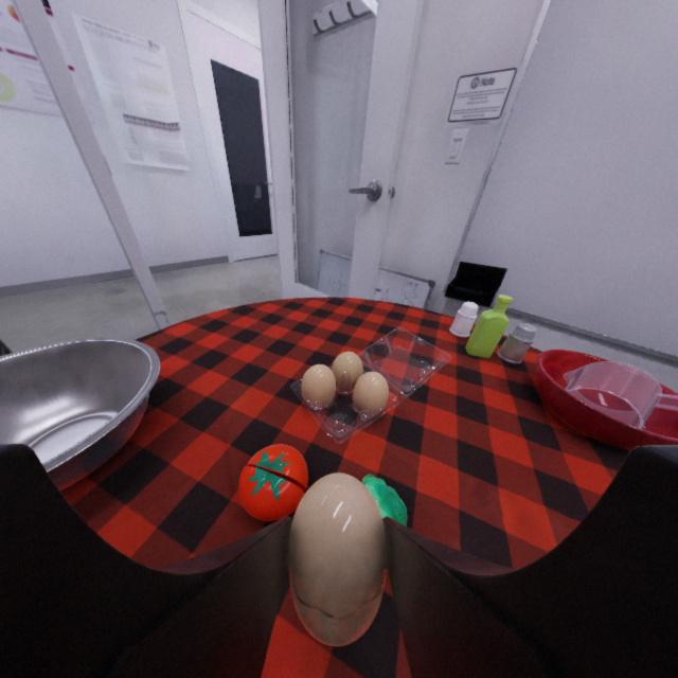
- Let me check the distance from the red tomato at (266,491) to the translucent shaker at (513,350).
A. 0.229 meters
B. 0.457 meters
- B. 0.457 meters
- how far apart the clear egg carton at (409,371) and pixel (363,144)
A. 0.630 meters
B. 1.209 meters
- B. 1.209 meters
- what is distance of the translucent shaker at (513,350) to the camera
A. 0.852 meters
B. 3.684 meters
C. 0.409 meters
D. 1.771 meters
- C. 0.409 meters
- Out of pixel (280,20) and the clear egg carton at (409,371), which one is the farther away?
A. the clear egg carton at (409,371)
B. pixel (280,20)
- B. pixel (280,20)
